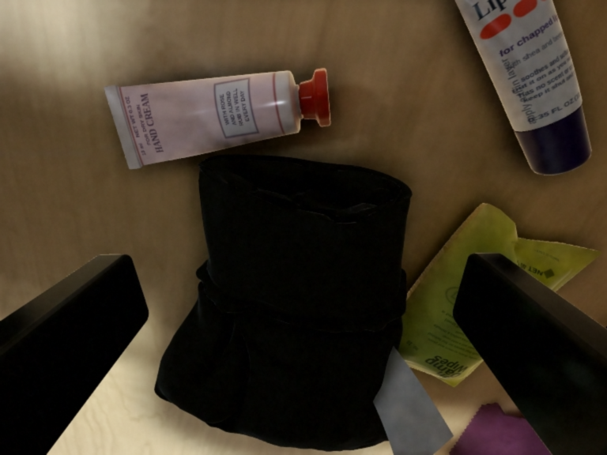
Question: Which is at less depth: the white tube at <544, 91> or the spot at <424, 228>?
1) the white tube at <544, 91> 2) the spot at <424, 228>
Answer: 1

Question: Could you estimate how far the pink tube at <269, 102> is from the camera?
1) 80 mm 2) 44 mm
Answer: 1

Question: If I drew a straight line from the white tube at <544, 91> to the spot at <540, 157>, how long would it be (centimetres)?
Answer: 2.3 cm.

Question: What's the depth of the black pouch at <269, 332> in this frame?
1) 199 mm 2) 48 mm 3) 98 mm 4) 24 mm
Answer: 3

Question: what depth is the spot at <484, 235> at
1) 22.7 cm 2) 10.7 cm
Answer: 2

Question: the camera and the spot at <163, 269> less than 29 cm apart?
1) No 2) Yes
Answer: 2

